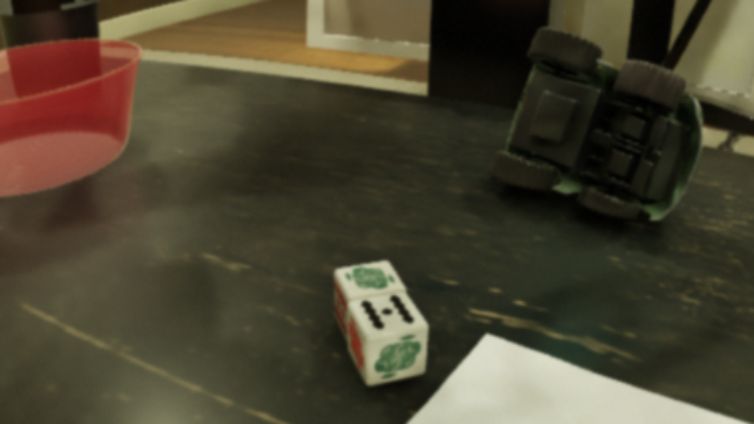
Q1. How wide does the hand have to open to take the toy car at pixel (624,161), in millimetres? Leave out the unit.
A1. 74

Q2. Could you figure out which of the white die at pixel (380,334) and the toy car at pixel (624,161) is farther away?
A2. toy car

